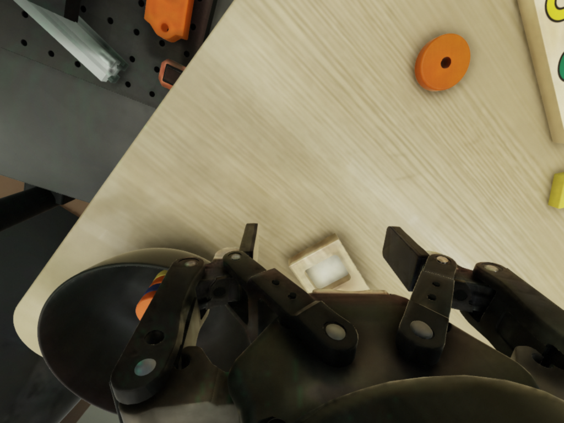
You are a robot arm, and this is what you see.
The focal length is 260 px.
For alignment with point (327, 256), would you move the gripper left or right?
Right, no doubt.
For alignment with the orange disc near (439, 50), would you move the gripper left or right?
Right, no doubt.
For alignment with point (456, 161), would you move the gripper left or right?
Right, no doubt.
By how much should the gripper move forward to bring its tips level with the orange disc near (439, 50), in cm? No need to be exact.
Around 6 cm to go.
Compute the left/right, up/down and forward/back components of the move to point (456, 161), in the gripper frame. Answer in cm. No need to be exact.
Move 13 cm right, 3 cm up and 7 cm forward.
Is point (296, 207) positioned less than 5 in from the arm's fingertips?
Yes.
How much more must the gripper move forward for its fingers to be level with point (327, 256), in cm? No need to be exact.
Something like 5 cm.
